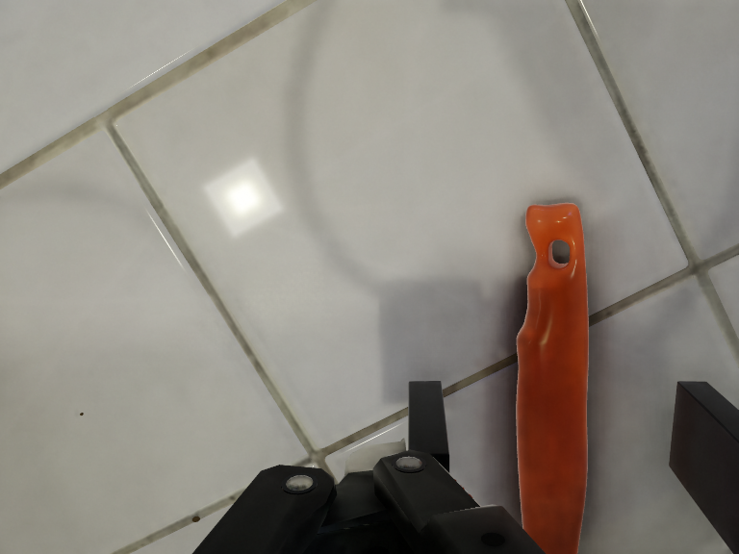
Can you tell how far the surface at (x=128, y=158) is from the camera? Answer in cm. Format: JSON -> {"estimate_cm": 18.1}
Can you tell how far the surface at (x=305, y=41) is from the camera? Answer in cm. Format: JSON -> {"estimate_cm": 17.2}
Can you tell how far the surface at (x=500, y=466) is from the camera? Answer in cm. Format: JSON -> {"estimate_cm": 19.7}
